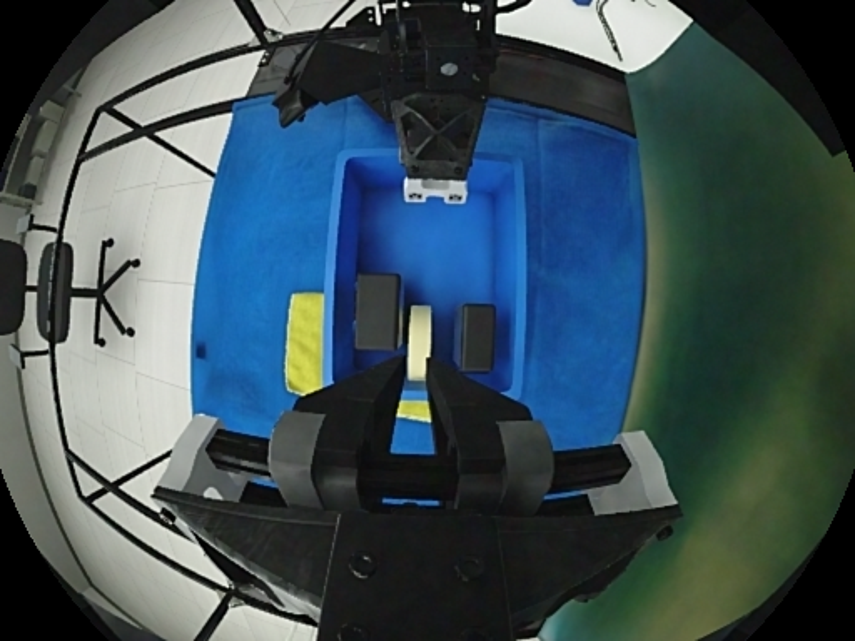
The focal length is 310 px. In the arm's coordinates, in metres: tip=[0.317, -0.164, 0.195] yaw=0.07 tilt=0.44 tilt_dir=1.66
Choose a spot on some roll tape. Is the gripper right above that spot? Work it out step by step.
Roll tape: at (421, 328)
Spot straight below the gripper: (419, 342)
Offset right in the picture ≈ 0.001 m
Offset up in the picture ≈ 0.012 m
Picture right, in the arm's axes = (cos(yaw), sin(yaw)) = (cos(0.07), sin(0.07)) = (0.998, 0.070)
Picture up, in the arm's axes = (-sin(yaw), cos(yaw)) = (-0.070, 0.998)
Move = offset right × picture right + offset up × picture up = 0.001 × (0.998, 0.070) + 0.012 × (-0.070, 0.998) = (0.000, 0.012) m
Goal = tip + move = (0.317, -0.164) + (0.000, 0.012) = (0.317, -0.152) m
Length of the move = √(0.000² + 0.012²) = 0.012 m
Lined up (within 0.02 m)? 0.012 < 0.02, so yes
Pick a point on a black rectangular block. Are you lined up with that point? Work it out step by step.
Black rectangular block: at (481, 329)
Spot straight below the gripper: (419, 342)
Offset right in the picture ≈ 0.052 m
Offset up in the picture ≈ 0.012 m
Picture right, in the arm's axes = (cos(yaw), sin(yaw)) = (cos(0.07), sin(0.07)) = (0.998, 0.070)
Picture up, in the arm's axes = (-sin(yaw), cos(yaw)) = (-0.070, 0.998)
Move = offset right × picture right + offset up × picture up = 0.052 × (0.998, 0.070) + 0.012 × (-0.070, 0.998) = (0.051, 0.016) m
Goal = tip + move = (0.317, -0.164) + (0.051, 0.016) = (0.368, -0.148) m
Length of the move = √(0.051² + 0.016²) = 0.053 m
Lined up (within 0.02 m)? 0.053 ≥ 0.02, so no
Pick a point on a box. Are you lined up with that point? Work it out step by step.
Box: at (371, 289)
Spot straight below the gripper: (419, 342)
Offset right in the picture ≈ -0.045 m
Offset up in the picture ≈ 0.043 m
Picture right, in the arm's axes = (cos(yaw), sin(yaw)) = (cos(0.07), sin(0.07)) = (0.998, 0.070)
Picture up, in the arm's axes = (-sin(yaw), cos(yaw)) = (-0.070, 0.998)
Move = offset right × picture right + offset up × picture up = -0.045 × (0.998, 0.070) + 0.043 × (-0.070, 0.998) = (-0.048, 0.040) m
Goal = tip + move = (0.317, -0.164) + (-0.048, 0.040) = (0.269, -0.124) m
Length of the move = √((-0.048)² + 0.040²) = 0.062 m
Lined up (within 0.02 m)? 0.062 ≥ 0.02, so no
